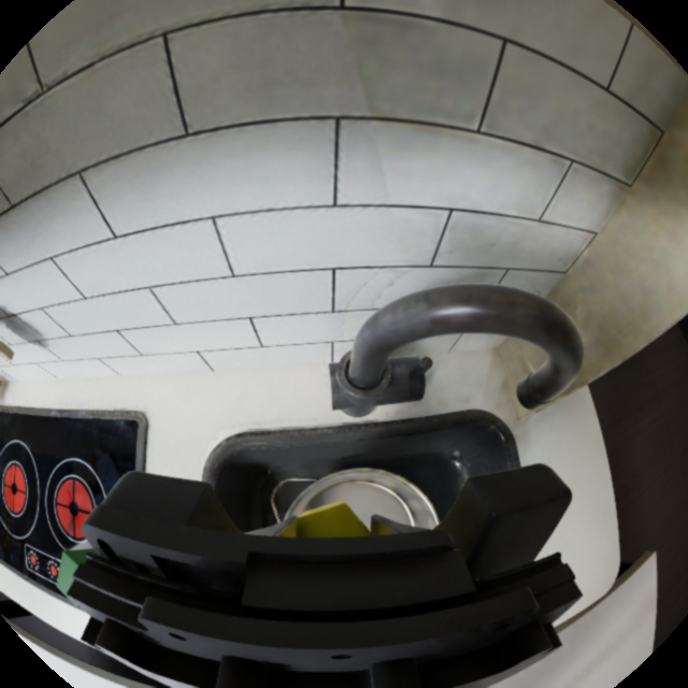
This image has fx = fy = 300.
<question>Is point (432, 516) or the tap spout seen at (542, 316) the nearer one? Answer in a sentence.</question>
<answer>Comparing how far point (432, 516) and the tap spout seen at (542, 316) are from the camera, the nearer is the tap spout seen at (542, 316).</answer>
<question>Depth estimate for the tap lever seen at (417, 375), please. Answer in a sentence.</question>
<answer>The range from the camera to the tap lever seen at (417, 375) is 0.187 m.</answer>
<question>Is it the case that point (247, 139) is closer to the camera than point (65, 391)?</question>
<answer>Yes.</answer>
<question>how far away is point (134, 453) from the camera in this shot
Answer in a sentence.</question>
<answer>The range from the camera to point (134, 453) is 0.191 m.</answer>
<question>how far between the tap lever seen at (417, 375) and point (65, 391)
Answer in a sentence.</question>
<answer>Measured point to point, the tap lever seen at (417, 375) and point (65, 391) are 0.335 m apart.</answer>
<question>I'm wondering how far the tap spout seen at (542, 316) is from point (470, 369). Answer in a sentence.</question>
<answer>The distance separating point (470, 369) and the tap spout seen at (542, 316) is roughly 0.152 m.</answer>
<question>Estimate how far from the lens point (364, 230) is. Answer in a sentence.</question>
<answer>Point (364, 230) lies at roughly 0.123 m from the camera.</answer>
